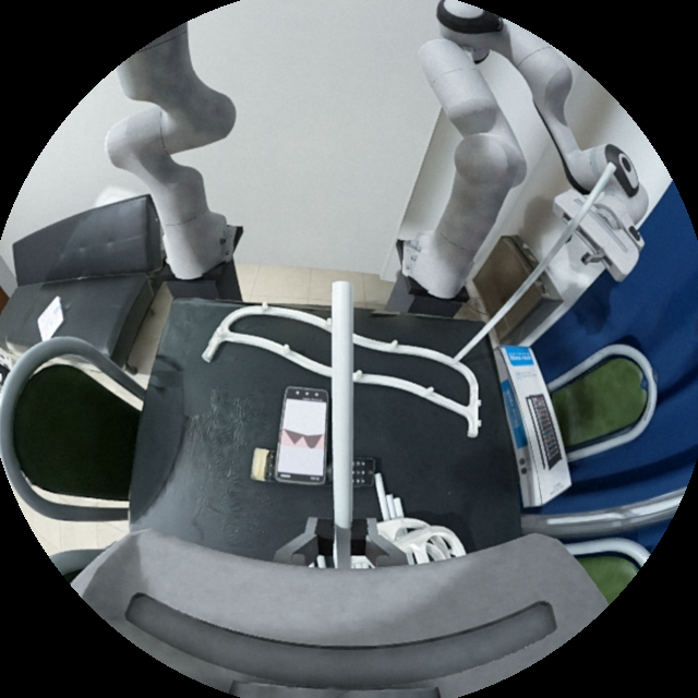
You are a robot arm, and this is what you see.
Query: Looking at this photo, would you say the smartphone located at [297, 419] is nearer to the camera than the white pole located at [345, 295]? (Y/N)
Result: N
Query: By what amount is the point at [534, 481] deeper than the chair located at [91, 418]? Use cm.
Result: approx. 29.4 cm
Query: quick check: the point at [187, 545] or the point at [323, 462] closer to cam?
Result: the point at [187, 545]
